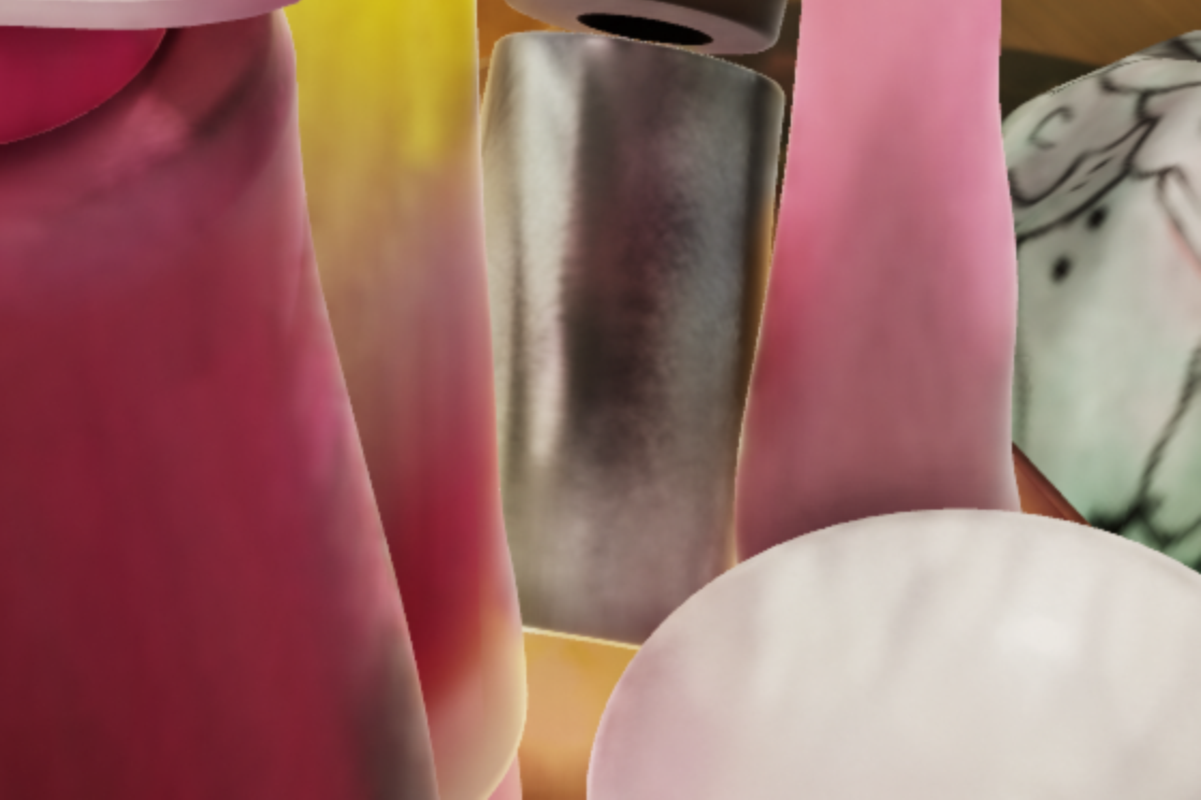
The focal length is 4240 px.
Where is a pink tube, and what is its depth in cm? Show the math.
Position in the image: (854, 362)
Endpoints: (775, 231), (1014, 231)
Apparent size = 1014 − 775 = 239 px
Actual size ≈ 2.5 cm
Distance = focal length × actual size ÷ apparent size = 4240 × 2.5 ÷ 239 = 44.4 cm
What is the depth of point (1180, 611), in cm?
43.3
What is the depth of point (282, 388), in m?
0.38
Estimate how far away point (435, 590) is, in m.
0.46
